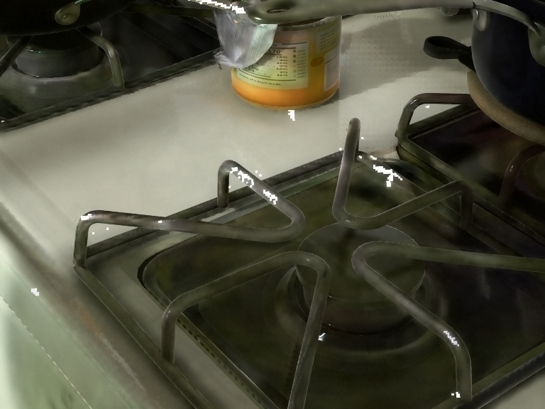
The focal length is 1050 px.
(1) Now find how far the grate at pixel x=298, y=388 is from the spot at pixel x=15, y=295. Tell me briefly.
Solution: It comes to 21.4 cm.
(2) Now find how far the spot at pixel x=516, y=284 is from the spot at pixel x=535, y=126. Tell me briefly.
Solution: It comes to 9.9 cm.
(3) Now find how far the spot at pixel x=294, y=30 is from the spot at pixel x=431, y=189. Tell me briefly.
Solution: It comes to 14.6 cm.
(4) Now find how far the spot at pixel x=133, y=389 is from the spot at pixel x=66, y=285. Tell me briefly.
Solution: It comes to 10.1 cm.
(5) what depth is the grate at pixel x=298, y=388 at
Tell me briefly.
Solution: 46.1 cm, roughly.
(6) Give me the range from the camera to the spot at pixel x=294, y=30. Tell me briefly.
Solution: I'd estimate 72.0 cm.
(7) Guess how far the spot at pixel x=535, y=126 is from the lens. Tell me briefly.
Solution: I'd say 64.2 cm.
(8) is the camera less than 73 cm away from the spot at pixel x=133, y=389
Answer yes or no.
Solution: yes
